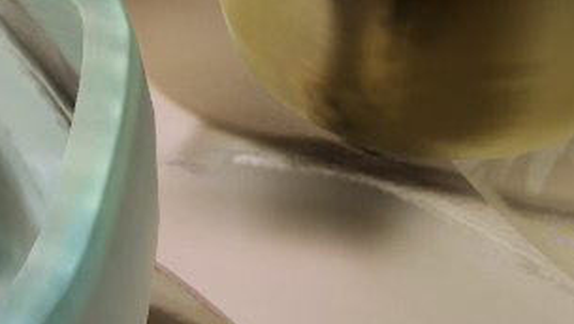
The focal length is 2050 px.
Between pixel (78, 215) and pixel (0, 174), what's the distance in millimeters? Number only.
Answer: 83
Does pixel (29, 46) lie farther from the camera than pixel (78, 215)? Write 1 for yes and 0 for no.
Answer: 1
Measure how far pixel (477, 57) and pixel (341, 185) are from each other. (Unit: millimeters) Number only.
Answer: 36
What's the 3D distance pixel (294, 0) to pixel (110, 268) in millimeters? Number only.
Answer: 106
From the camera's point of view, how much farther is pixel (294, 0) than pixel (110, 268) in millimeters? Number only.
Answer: 96
